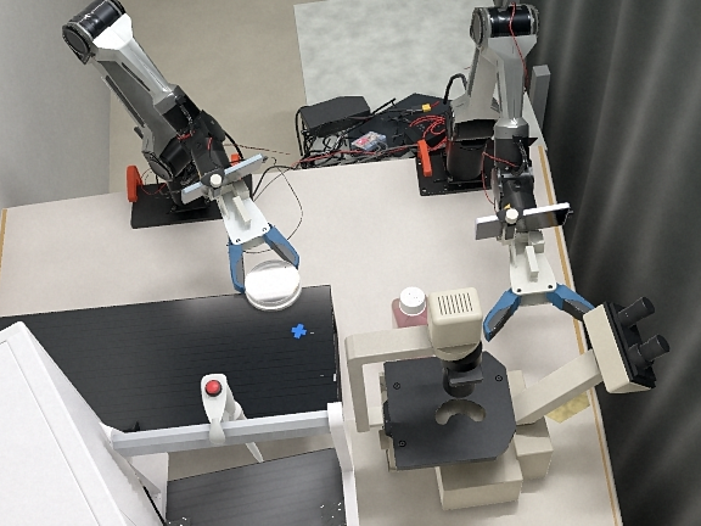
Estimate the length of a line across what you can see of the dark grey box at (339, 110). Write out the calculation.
Real size ~ 14.8 cm
Opposite edges: (304, 123), (365, 101)
Size in pixels = sqrt((365 - 304)**2 + (123 - 101)**2) = 65 px
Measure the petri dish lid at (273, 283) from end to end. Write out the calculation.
Real size ~ 9.2 cm
Opposite edges: (244, 283), (300, 283)
Size in pixels = 300 - 244 = 56 px
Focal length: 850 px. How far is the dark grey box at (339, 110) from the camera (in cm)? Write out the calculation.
Depth = focal length * real size / size in pixels = 850 * 14.8 / 65 = 193.5 cm
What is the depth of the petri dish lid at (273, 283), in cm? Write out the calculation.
Depth = focal length * real size / size in pixels = 850 * 9.2 / 56 = 139.6 cm
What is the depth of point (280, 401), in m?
1.278
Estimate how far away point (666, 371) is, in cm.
139.5
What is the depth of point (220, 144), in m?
1.467
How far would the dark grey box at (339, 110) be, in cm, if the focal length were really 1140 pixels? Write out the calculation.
Depth = focal length * real size / size in pixels = 1140 * 14.8 / 65 = 259.6 cm
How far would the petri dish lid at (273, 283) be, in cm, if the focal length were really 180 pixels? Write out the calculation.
Depth = focal length * real size / size in pixels = 180 * 9.2 / 56 = 29.6 cm
